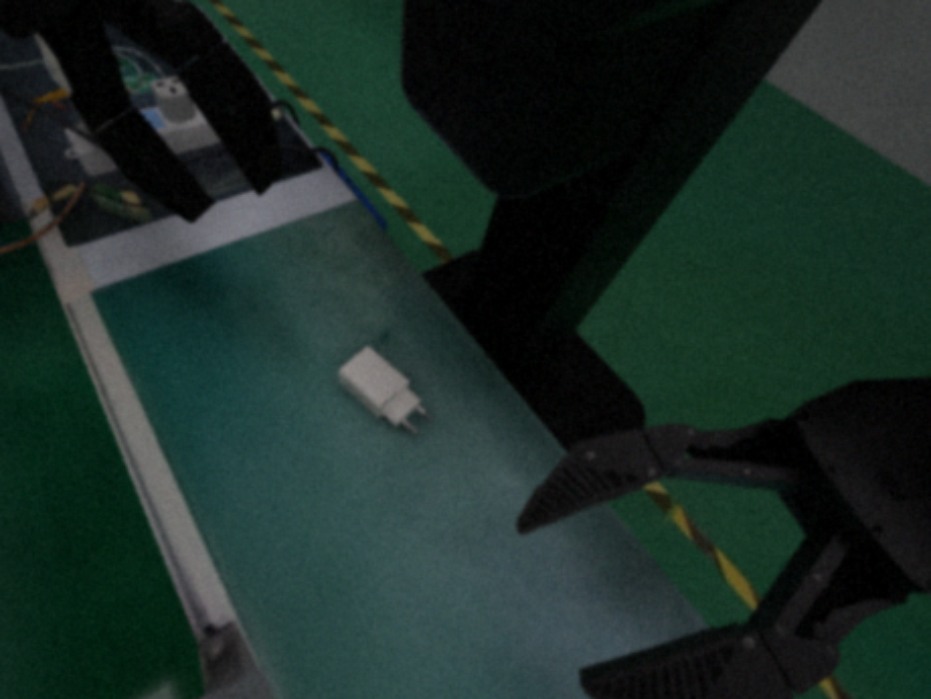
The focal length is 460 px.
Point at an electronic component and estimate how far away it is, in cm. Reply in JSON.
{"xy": [140, 211], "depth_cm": 47.5}
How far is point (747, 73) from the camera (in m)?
0.432
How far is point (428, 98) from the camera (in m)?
0.369
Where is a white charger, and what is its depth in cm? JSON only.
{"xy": [373, 392], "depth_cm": 39.9}
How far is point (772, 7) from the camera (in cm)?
36.3
